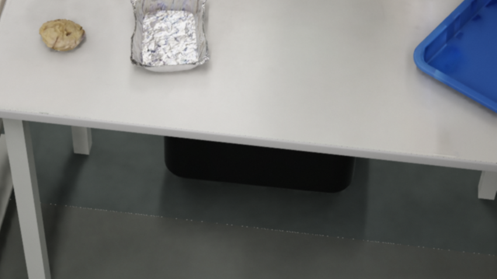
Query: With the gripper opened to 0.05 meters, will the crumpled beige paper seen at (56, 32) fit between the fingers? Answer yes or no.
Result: No.
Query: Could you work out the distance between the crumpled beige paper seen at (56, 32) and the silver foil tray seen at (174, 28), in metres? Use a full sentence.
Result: Between the crumpled beige paper seen at (56, 32) and the silver foil tray seen at (174, 28), the distance is 0.24 meters.
